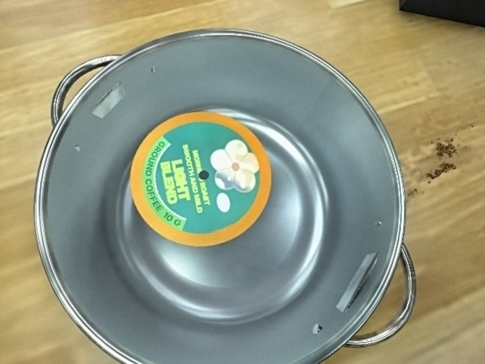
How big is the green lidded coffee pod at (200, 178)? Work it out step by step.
True span ≈ 5.1 cm
Endpoints: (130, 178), (271, 178)
Span in the image = 271 − 130 = 141 px
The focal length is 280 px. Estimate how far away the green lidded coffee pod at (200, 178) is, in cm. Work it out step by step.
Distance = focal length × true span ÷ span in the image = 280 × 5.1 ÷ 141 = 10.1 cm
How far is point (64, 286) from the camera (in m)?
0.08
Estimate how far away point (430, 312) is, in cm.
14.3
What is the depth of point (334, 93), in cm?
11.5
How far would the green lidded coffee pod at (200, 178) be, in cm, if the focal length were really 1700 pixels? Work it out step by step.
Distance = focal length × true span ÷ span in the image = 1700 × 5.1 ÷ 141 = 61.5 cm
